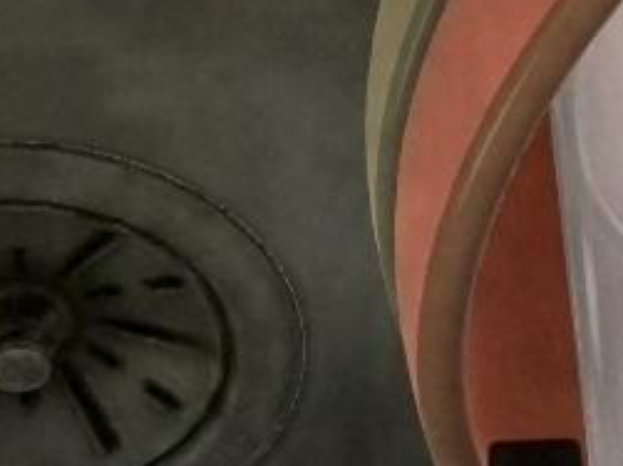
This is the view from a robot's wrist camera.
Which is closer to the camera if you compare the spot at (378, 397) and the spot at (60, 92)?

spot at (60, 92)

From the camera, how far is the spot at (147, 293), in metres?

0.27

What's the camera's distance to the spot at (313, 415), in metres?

0.28

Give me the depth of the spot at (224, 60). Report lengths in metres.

0.22

